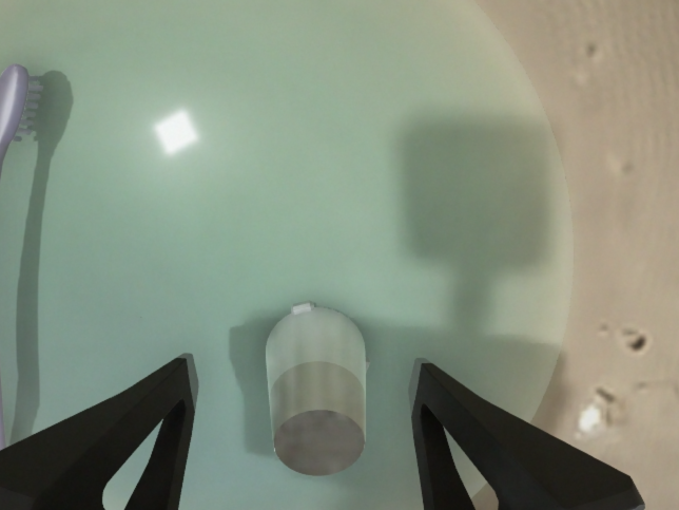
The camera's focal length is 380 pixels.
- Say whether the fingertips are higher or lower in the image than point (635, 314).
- In the image, the fingertips appear lower than point (635, 314).
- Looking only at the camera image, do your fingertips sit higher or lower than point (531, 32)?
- The fingertips are lower in the camera image.
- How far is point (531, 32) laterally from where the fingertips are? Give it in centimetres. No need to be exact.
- Approximately 6 cm to the right.
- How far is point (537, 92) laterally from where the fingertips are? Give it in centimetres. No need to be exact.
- Approximately 6 cm to the right.
